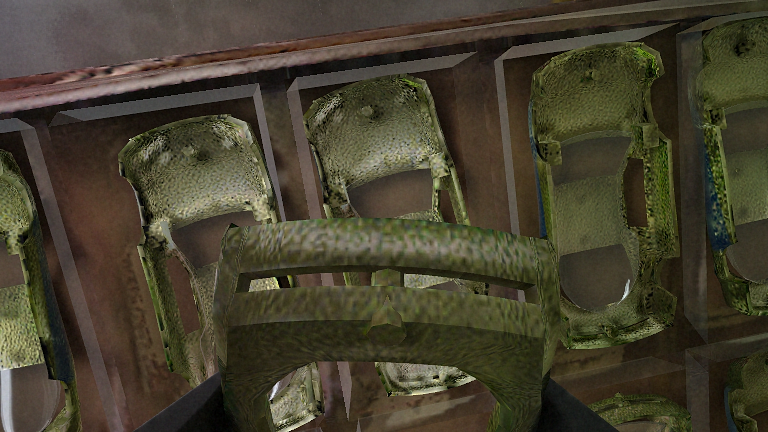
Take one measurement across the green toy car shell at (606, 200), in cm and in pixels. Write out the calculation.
Physical size: about 12.7 cm
Endpoints: (591, 45), (620, 344)
Size in the image = sqrt((620 - 591)^2 + (344 - 45)^2) = 300 px
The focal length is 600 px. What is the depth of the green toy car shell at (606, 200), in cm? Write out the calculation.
Depth = focal length * physical size / size in the image = 600 * 12.7 / 300 = 25.4 cm
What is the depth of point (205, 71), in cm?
19.7
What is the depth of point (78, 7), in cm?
41.1
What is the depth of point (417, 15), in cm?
44.5
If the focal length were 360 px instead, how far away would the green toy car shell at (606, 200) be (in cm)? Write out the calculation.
Depth = focal length * physical size / size in the image = 360 * 12.7 / 300 = 15.2 cm
